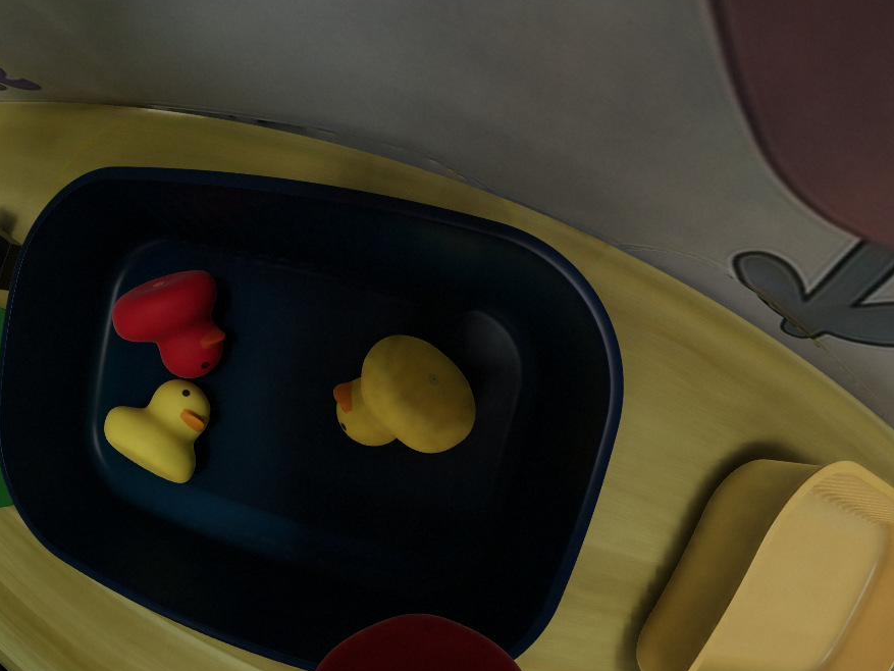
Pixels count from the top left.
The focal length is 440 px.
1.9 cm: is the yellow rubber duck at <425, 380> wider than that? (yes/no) yes
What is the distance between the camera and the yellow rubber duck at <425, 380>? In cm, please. It's about 15.0 cm away.
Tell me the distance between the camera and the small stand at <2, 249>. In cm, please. 17.1 cm or so.
